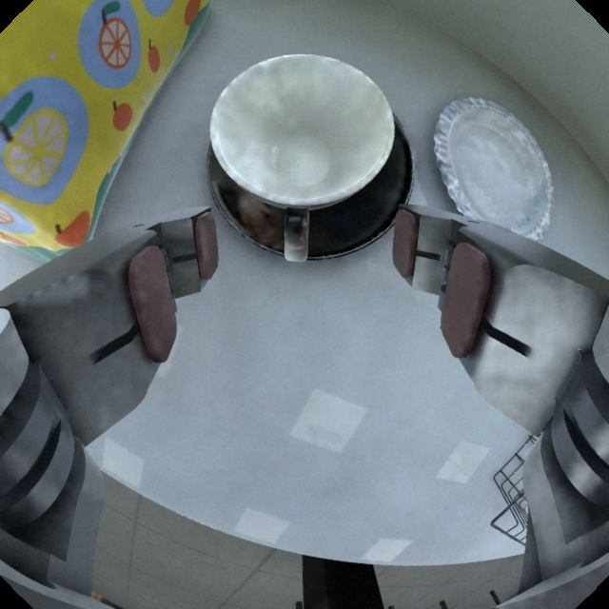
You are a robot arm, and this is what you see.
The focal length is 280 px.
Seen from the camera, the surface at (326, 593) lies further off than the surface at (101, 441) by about 13.4 centimeters.
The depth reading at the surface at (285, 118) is 18.2 centimeters.
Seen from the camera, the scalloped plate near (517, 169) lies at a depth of 20.5 centimeters.
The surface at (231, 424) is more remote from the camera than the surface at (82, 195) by 9.7 centimeters.
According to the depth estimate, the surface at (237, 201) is 19.3 centimeters from the camera.
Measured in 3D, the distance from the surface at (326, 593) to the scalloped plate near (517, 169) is 78.6 centimeters.
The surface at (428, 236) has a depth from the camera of 10.5 centimeters.
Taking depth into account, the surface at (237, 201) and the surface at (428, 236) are 14.2 centimeters apart.
